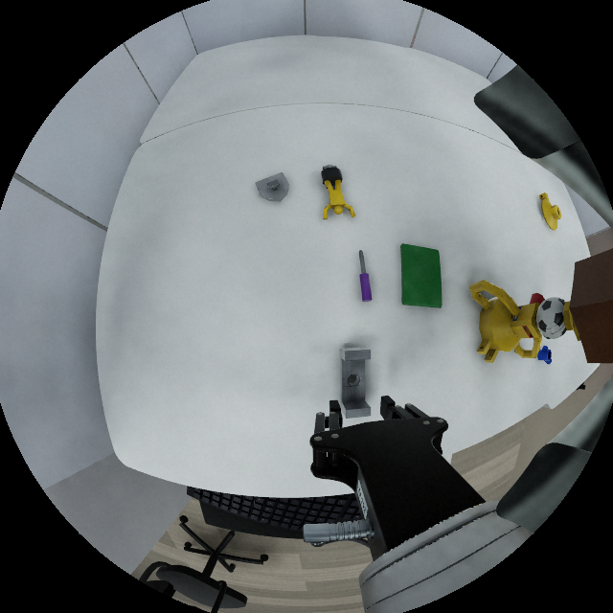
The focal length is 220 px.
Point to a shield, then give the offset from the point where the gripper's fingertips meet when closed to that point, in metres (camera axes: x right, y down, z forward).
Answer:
(273, 191), offset (-0.088, -0.231, 0.062)

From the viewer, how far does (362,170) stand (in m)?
0.254

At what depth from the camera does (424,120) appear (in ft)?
0.898

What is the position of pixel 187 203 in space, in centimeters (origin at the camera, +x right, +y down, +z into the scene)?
(-16.4, -14.1, 25.1)

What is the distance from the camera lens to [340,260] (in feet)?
0.778

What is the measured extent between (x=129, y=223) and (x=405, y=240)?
1.305 ft

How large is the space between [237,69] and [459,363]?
0.765m

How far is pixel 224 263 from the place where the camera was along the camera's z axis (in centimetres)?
23.8

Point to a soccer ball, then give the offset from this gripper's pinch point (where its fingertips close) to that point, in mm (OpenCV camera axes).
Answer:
(545, 321), offset (189, -76, -54)

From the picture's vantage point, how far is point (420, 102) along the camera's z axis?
0.283m

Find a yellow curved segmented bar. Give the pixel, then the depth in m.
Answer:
(483, 283), 0.194 m

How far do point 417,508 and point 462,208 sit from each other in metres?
0.349

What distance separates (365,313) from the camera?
0.230 meters

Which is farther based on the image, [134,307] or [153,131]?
[153,131]

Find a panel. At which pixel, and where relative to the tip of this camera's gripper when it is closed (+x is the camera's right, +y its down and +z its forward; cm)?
(422, 280), offset (8.5, -12.1, 4.7)

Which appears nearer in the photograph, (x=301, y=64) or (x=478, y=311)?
(x=478, y=311)

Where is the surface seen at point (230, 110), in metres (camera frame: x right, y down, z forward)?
(-0.141, -0.362, 0.279)

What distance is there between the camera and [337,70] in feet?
0.973

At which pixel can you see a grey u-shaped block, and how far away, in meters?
[355,391], 0.207 meters

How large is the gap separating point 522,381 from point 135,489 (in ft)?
3.393

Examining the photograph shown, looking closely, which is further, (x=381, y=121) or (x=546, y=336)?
(x=381, y=121)

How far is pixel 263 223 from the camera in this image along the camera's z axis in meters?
0.244
